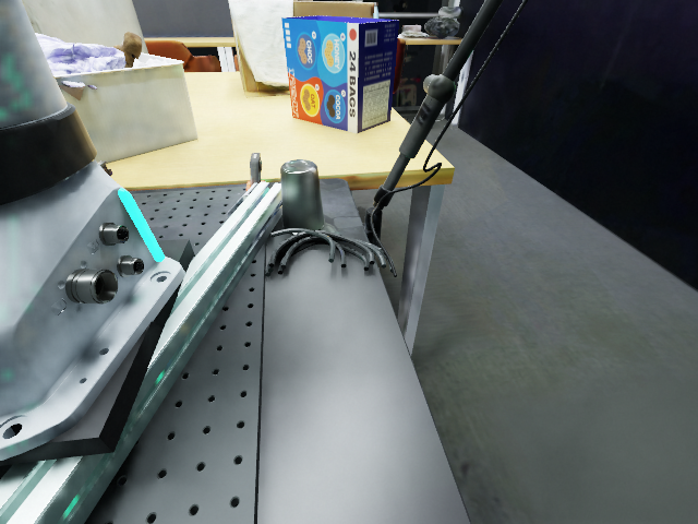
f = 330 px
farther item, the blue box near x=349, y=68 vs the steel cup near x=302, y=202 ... The blue box.
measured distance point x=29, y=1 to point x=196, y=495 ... 117cm.
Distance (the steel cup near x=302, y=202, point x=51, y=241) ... 28cm.
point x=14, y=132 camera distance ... 19cm.
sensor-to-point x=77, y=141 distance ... 23cm.
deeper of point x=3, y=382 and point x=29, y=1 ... Point x=29, y=1.
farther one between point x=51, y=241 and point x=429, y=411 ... Point x=429, y=411.
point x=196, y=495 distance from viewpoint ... 22cm.
